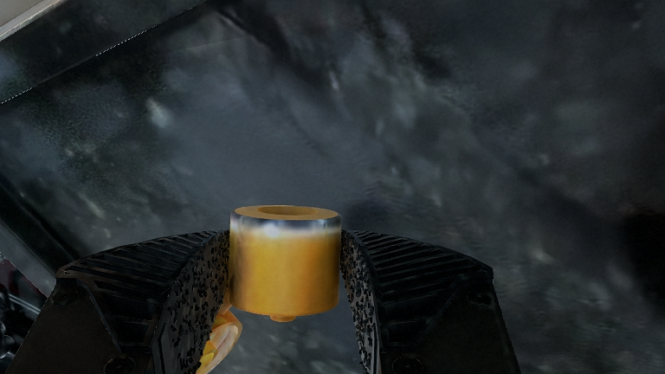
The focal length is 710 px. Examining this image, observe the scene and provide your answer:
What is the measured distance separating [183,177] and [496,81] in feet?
0.42

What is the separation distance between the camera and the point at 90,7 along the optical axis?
8.37 inches

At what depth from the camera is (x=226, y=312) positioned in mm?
186

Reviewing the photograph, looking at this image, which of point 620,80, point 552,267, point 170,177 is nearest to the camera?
point 620,80

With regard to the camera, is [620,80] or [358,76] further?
[358,76]

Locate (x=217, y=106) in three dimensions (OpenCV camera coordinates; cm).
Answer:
(-3.9, -2.7, 23.9)

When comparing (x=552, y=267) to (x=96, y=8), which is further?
(x=552, y=267)

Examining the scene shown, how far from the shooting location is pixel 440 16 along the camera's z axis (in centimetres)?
18.8

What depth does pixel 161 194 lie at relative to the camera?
0.28 meters

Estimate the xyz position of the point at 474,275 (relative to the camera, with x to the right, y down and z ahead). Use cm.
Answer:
(2.9, 1.8, 14.4)

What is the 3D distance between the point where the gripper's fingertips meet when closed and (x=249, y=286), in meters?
0.03

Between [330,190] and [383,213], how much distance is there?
2.0cm

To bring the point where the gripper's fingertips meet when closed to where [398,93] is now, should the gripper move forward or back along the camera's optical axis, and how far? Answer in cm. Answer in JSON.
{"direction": "forward", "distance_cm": 1.9}

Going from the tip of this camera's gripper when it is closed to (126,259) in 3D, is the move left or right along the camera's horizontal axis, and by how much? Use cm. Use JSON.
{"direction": "left", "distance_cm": 3.3}

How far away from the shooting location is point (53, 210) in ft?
1.04

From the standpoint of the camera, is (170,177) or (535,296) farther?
(170,177)

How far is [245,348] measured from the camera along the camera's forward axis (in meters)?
0.34

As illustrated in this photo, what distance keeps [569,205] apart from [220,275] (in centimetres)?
10.9

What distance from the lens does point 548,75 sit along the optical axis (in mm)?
189

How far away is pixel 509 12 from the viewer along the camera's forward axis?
181 mm

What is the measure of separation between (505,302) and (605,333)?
0.117 feet

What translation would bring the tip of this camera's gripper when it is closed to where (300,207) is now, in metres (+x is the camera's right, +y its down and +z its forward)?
(0.003, -0.005, -0.002)

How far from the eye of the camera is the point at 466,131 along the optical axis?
0.690 feet

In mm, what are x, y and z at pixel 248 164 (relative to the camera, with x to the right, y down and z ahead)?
(-30, -8, 252)

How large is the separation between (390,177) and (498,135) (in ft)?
0.14

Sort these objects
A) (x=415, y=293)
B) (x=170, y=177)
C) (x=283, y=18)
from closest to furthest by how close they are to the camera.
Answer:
(x=415, y=293)
(x=283, y=18)
(x=170, y=177)
